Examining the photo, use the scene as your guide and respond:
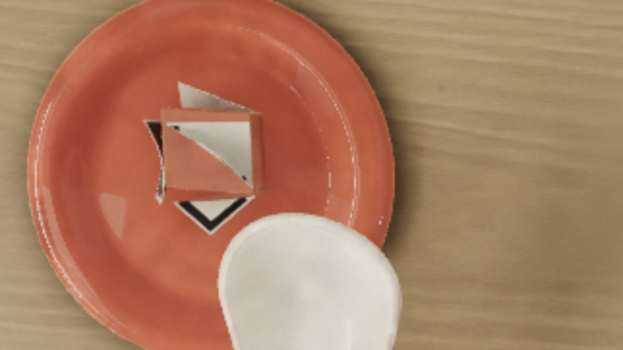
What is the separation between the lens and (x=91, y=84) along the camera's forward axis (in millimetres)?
185

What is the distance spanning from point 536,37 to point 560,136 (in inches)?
1.41

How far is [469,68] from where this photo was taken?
0.622ft

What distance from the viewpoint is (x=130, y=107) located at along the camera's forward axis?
19.2cm

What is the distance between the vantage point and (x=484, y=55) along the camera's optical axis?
189mm

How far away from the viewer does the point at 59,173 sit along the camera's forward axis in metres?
0.188

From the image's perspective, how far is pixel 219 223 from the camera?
172 millimetres

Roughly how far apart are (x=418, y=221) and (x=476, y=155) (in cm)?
3.1

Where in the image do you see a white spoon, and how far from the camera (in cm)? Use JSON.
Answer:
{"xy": [281, 312], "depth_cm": 14.1}

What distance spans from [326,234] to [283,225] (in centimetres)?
1.0

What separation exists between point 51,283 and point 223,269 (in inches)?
4.38

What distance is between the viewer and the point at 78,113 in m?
0.187

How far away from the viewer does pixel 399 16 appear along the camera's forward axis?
18.9 centimetres

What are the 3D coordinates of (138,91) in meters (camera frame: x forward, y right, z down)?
(0.191, -0.064, -0.031)

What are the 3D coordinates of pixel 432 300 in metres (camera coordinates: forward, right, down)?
(0.196, 0.044, 0.046)
